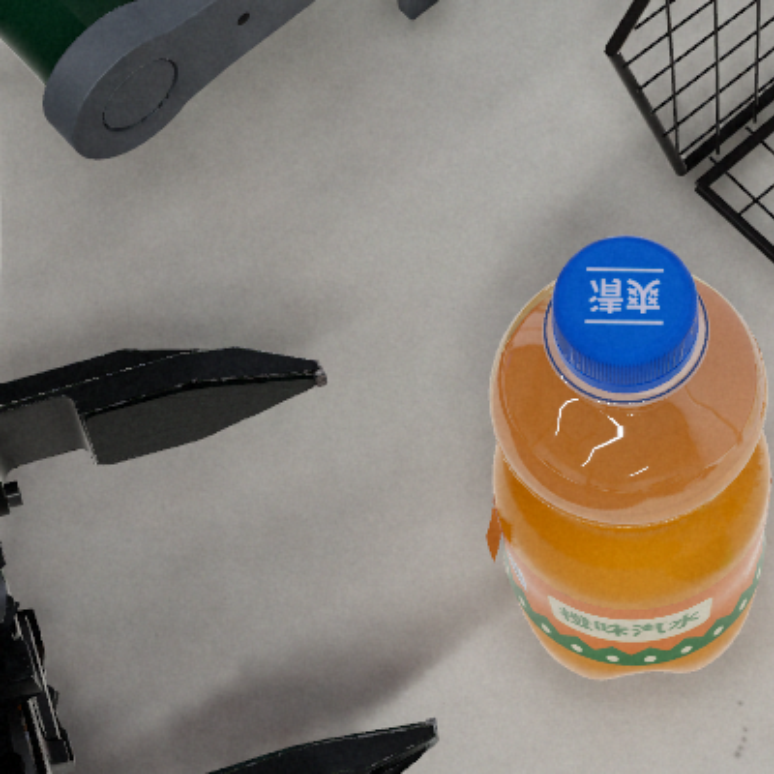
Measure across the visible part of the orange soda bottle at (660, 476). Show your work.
True size: about 5.9 cm
Edge pixels: (493, 481), (769, 473)
Apparent size = sqrt((769 - 493)^2 + (481 - 473)^2) = 276 px
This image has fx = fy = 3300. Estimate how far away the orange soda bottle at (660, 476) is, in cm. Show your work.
Distance from the camera = focal length * true size / apparent size = 3300 * 5.9 / 276 = 70.5 cm
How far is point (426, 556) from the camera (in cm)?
78.5
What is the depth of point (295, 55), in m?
0.842
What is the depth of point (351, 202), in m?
0.824
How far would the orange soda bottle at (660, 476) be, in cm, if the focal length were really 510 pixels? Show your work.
Distance from the camera = focal length * true size / apparent size = 510 * 5.9 / 276 = 10.9 cm
